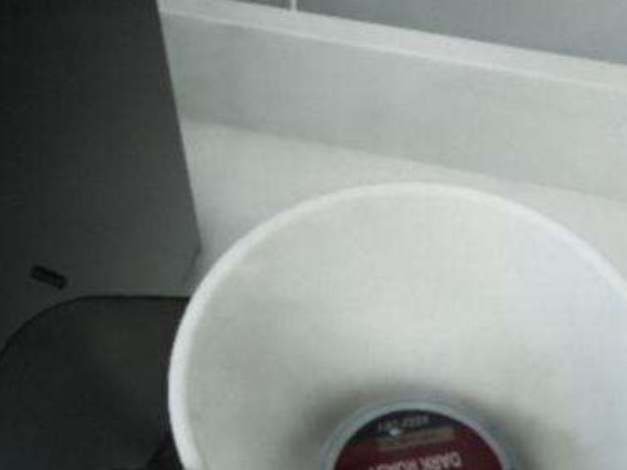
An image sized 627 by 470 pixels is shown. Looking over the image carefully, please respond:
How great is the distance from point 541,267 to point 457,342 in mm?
37

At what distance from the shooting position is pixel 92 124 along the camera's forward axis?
436mm

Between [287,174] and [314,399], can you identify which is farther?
[287,174]

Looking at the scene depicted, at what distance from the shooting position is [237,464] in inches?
7.85

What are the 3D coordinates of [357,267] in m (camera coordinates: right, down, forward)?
(0.010, 0.007, 0.202)

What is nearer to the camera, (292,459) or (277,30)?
(292,459)

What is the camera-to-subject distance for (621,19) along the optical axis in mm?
576

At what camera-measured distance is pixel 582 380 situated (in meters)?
0.190

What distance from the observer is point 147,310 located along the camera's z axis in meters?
0.348

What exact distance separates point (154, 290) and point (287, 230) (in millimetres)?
391

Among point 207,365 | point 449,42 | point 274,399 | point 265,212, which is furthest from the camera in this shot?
point 265,212

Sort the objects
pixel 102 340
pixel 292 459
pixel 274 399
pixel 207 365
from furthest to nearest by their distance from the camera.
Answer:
1. pixel 102 340
2. pixel 292 459
3. pixel 274 399
4. pixel 207 365

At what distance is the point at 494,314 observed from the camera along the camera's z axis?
205mm

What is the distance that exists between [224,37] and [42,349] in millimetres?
352

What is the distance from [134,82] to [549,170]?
12.52 inches

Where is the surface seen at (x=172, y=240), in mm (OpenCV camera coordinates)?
(-86, 4, 578)

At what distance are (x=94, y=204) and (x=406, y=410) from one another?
0.884 feet

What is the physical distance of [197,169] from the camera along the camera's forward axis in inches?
27.00

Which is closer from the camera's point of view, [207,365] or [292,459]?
[207,365]

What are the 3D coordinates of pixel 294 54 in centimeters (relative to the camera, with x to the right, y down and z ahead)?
(-1.3, -12.3, 63.6)

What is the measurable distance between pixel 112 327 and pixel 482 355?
0.560 ft

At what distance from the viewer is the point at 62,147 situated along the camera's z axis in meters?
0.412

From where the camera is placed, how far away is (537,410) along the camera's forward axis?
0.210 meters
